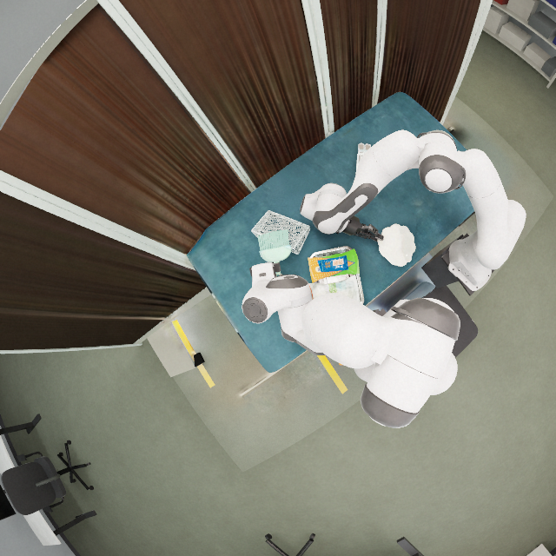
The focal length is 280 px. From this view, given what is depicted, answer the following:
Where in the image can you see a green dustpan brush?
[276,252]

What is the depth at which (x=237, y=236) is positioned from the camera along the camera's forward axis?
4.024 feet

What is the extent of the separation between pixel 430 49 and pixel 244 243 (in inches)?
55.58

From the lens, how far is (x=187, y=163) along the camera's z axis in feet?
3.129

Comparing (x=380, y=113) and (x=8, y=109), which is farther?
(x=380, y=113)

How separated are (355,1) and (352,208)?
783 millimetres

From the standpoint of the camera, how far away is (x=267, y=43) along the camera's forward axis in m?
0.654

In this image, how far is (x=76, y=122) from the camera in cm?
48.1

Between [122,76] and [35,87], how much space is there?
26.1 cm

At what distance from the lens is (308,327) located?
48.7 cm

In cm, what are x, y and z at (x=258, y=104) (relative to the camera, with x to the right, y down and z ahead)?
(-7.2, -64.1, 89.9)

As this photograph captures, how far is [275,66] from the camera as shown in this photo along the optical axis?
2.477 ft

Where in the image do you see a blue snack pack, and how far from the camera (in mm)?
(330, 265), 1057 mm

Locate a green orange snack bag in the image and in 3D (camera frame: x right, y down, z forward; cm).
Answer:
[354,266], at (29.7, -4.6, 106.8)

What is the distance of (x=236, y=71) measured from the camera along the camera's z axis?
0.723m

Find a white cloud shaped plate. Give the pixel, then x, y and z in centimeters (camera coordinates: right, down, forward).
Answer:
(403,249), at (49.9, -11.2, 103.4)

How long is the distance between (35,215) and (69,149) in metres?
0.186

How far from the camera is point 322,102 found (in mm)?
988

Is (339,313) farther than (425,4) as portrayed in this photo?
No

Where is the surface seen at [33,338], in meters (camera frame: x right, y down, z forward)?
(-1.232, 0.304, 1.009)

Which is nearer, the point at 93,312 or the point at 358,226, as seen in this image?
the point at 358,226
